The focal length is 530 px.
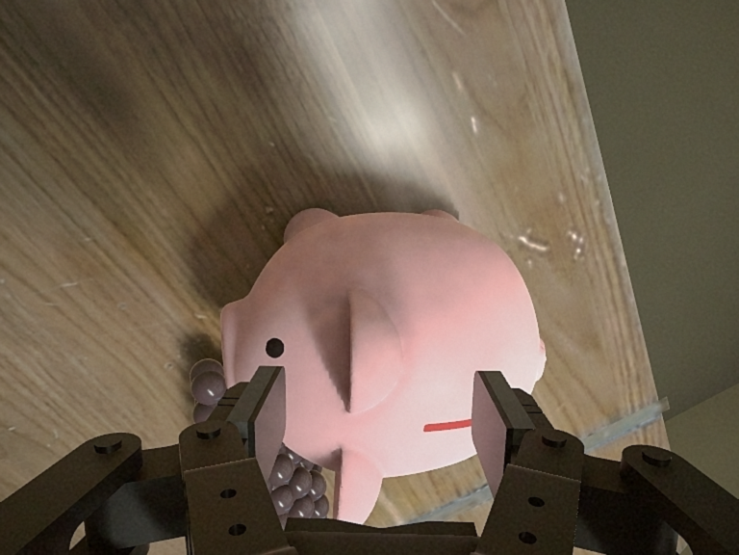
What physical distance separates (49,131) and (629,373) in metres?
0.386

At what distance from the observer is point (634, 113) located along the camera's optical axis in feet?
4.094

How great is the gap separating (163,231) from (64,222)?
0.147ft

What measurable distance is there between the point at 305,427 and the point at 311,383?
0.020 m

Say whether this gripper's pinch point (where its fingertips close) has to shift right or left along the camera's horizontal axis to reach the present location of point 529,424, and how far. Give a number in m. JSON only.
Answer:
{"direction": "right", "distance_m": 0.033}

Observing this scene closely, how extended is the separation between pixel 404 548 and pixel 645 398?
0.382 metres

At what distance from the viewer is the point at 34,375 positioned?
0.294 m

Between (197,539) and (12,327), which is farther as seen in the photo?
(12,327)

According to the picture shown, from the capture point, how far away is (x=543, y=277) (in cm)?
33.0

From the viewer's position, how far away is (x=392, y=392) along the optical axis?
0.198 meters

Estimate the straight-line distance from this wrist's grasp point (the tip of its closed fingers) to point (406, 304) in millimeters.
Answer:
54

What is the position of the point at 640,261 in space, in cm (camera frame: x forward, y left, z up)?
(145.8, -73.9, 4.3)

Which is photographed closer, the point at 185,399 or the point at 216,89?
the point at 216,89

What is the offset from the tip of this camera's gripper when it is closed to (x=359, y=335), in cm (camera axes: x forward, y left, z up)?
(1.9, 0.6, 1.7)

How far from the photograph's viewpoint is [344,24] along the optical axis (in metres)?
0.242

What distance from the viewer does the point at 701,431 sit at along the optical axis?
1.718 m

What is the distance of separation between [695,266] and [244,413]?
1.675 metres

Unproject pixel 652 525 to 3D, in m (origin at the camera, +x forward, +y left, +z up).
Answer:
(0.101, -0.054, -0.047)

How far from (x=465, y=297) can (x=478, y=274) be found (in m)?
0.014

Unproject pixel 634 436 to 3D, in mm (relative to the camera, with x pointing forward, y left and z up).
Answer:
(420, -208, -125)

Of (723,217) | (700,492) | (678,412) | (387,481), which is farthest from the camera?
(678,412)

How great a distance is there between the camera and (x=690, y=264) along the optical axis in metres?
1.497

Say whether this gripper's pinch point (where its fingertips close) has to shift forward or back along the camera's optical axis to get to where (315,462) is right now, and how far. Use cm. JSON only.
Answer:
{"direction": "forward", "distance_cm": 6.9}

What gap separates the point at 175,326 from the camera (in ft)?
0.972

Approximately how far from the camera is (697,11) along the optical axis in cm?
116.3

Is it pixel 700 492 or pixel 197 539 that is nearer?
pixel 197 539

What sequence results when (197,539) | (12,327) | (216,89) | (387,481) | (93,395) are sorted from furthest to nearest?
(387,481), (93,395), (12,327), (216,89), (197,539)
